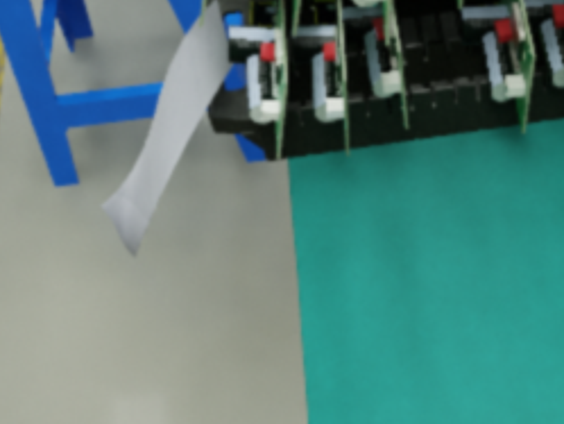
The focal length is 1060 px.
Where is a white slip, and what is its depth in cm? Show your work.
Pixel: (180, 107)
Opposite edges: (117, 232), (222, 22)
Size in the image = sqrt((222 - 117)^2 + (232 - 22)^2) = 235 px
Actual size: about 13.7 cm
Depth = focal length * actual size / size in the image = 1060 * 13.7 / 235 = 61.8 cm
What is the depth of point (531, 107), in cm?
62.1
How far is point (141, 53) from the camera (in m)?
1.723
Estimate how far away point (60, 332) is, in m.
1.436
